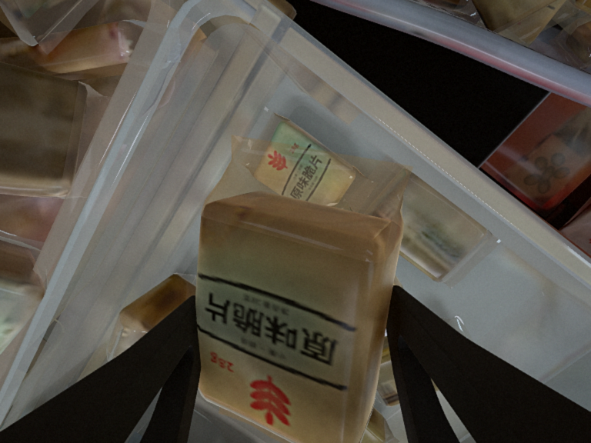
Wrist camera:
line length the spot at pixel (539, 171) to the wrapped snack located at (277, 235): 47.3 cm
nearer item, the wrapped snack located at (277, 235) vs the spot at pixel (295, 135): the wrapped snack located at (277, 235)
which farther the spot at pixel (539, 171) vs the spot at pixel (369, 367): the spot at pixel (539, 171)
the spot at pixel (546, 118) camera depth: 42.3 cm
